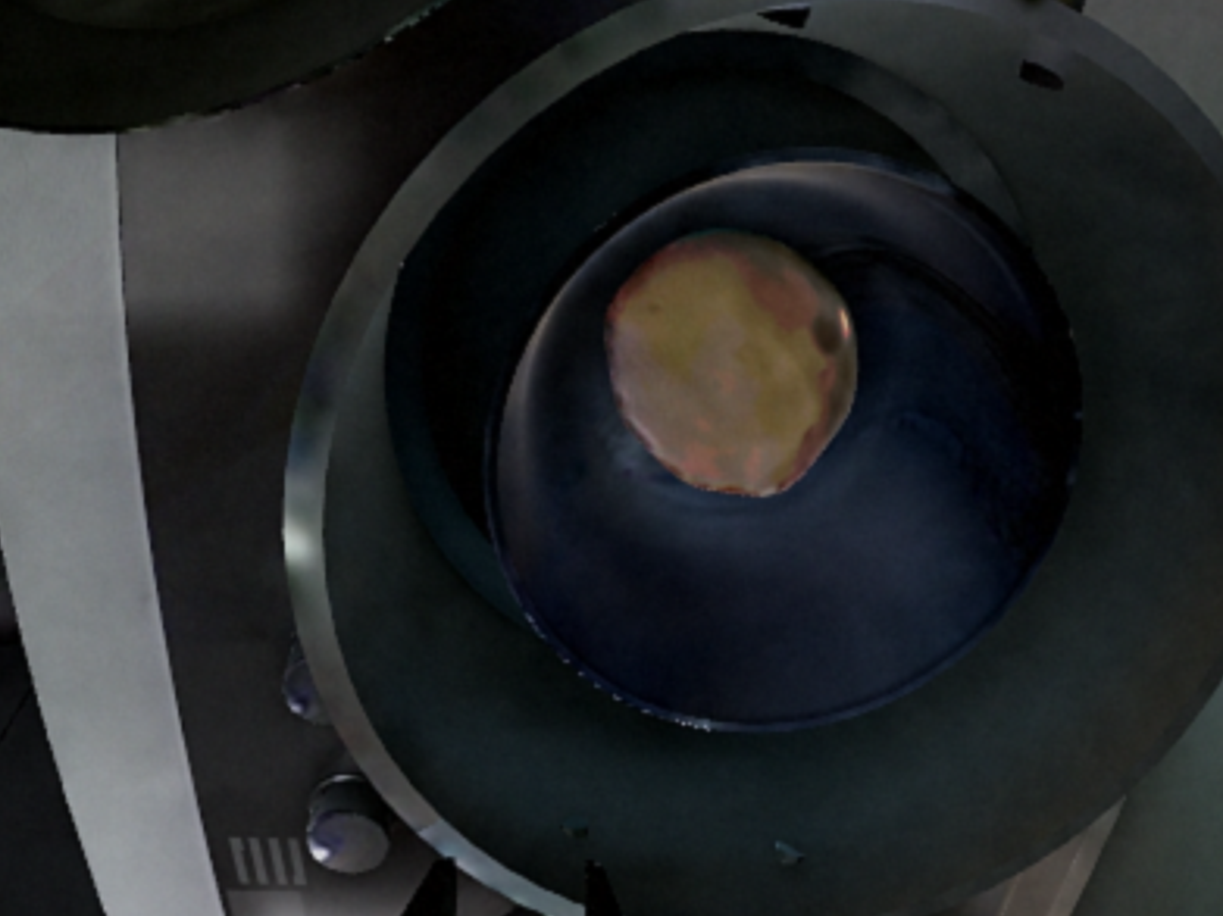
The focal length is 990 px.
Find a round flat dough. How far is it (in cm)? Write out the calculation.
Pixel: (774, 370)
Endpoints: (644, 446), (819, 272)
Span in pixels = √((819 - 644)² + (446 - 272)²) = 247 px
True span ≈ 8.0 cm
Depth = focal length × true span / span in pixels = 990 × 8.0 / 247 = 32.1 cm
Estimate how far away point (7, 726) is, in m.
1.059
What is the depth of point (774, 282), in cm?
29.5
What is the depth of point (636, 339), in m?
0.298
